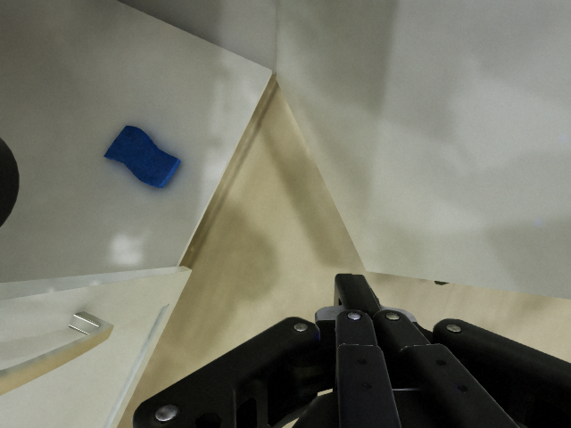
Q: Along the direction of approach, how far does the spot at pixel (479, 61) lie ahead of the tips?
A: 0.073 m
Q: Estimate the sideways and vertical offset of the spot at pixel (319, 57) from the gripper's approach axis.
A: right: 0.016 m and up: 0.155 m
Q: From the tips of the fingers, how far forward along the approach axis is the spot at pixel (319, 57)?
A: 0.336 m
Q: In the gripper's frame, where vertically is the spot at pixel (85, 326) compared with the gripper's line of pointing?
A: down: 0.082 m
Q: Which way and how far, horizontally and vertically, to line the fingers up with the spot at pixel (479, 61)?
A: right: 0.084 m and up: 0.110 m
